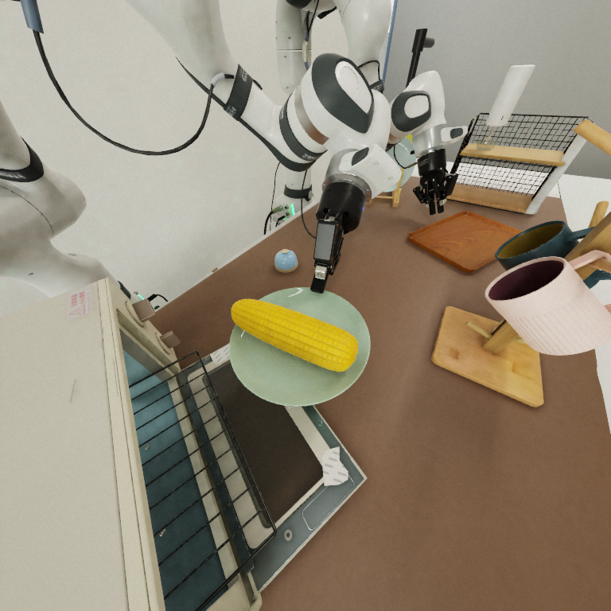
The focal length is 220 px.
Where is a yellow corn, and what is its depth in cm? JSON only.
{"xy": [308, 335], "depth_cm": 24.8}
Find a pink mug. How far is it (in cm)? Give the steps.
Location: (529, 301)
Endpoints: (545, 256), (558, 355)
Size in pixels = sqrt((558 - 545)^2 + (355 - 256)^2) = 100 px
Physical size ≈ 12.0 cm
Depth = focal length * physical size / size in pixels = 220 * 12.0 / 100 = 26.4 cm
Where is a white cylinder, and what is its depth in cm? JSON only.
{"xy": [513, 91], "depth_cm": 64.4}
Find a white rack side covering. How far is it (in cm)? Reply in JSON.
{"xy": [539, 197], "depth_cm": 72.4}
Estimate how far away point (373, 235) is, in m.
0.710
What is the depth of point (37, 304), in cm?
25.1
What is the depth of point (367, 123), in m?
0.332
